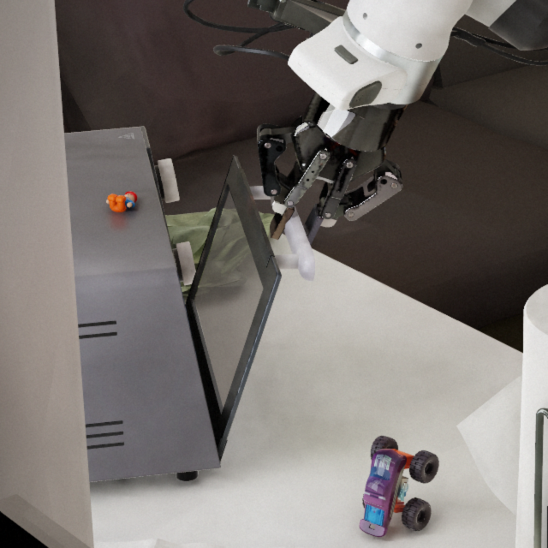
How far into the scene is the toy monster truck seen at [377, 493], counting from the camera in meters? Return JSON.
Answer: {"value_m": 1.62}
Estimate the real-world distance between the paper towel holder seen at [538, 540] and the toy monster truck seen at [377, 493]. Measure in meters. Return JSON.
Answer: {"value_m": 0.28}
I'm trying to figure out how much farther back pixel [236, 469] is than the paper towel holder seen at [538, 540]. Any idea in meters? Return JSON.
Answer: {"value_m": 0.39}
